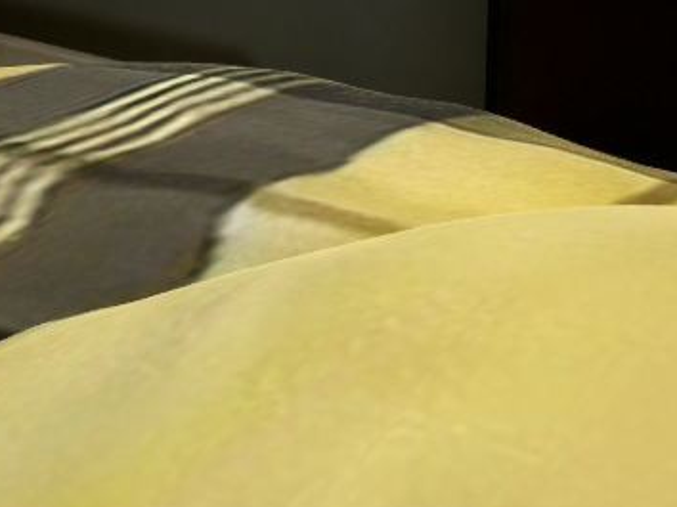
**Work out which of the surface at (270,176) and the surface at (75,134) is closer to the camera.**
The surface at (270,176).

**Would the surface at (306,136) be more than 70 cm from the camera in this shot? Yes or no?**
No.

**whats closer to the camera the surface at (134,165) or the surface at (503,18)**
The surface at (134,165).

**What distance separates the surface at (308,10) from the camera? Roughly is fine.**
186 cm.

